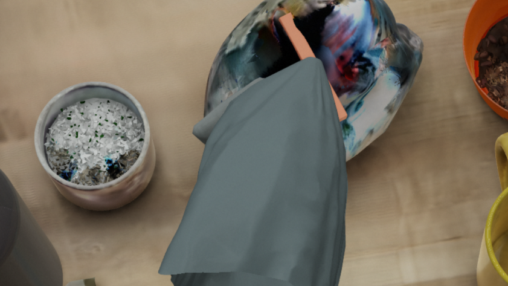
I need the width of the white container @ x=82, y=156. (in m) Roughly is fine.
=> 0.08 meters
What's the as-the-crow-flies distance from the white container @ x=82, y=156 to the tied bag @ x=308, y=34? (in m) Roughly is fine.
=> 0.19 meters
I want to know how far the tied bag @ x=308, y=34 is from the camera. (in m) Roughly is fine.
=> 1.03 meters
